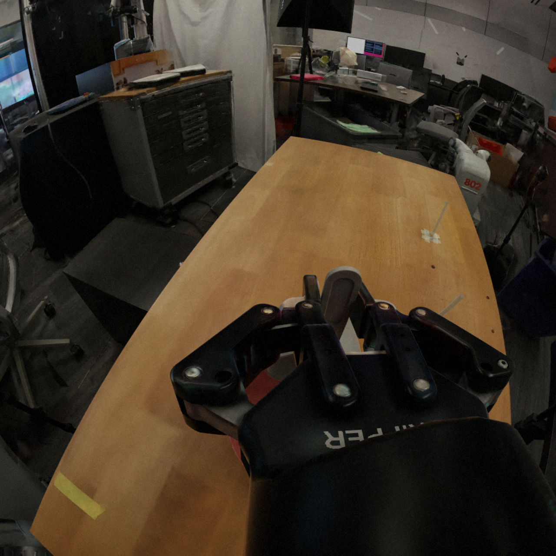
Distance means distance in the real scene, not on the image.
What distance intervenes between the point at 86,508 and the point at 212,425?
1.118ft

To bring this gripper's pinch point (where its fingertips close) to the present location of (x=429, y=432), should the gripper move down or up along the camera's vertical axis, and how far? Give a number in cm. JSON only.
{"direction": "down", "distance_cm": 1.9}

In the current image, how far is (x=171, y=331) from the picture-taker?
15.09 inches

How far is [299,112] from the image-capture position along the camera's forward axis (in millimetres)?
1155

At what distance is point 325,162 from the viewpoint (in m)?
0.755

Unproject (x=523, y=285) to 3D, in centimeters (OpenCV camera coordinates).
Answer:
(120.3, 3.7, 98.9)

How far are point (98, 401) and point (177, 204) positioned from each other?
1815 mm

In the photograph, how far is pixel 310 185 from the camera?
2.158ft

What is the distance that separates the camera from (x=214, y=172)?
1.789m

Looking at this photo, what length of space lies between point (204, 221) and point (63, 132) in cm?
109.2

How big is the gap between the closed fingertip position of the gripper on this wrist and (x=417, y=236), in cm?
46.9

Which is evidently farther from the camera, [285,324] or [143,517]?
[143,517]

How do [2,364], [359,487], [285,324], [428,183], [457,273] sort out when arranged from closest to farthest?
1. [359,487]
2. [285,324]
3. [457,273]
4. [428,183]
5. [2,364]

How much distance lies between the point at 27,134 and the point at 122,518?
1.803 meters

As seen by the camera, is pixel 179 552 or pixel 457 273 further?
pixel 457 273

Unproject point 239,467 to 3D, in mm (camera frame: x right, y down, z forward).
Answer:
(-44, 218, 266)

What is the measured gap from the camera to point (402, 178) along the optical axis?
2.367 ft

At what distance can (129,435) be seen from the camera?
278mm

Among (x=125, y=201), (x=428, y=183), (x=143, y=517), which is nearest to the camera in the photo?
(x=143, y=517)

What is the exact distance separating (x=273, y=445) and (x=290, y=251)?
0.447 m

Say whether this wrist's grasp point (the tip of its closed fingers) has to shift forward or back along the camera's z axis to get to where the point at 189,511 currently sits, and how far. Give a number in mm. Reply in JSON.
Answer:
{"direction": "forward", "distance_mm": 53}

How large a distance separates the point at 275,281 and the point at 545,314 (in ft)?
4.622

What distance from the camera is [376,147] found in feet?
5.664

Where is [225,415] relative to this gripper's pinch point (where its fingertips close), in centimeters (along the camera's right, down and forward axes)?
(-4.9, 3.5, -9.4)

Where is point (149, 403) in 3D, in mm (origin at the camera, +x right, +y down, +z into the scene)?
(-168, 164, 309)

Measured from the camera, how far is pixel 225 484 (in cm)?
25.1

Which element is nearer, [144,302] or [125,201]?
[144,302]
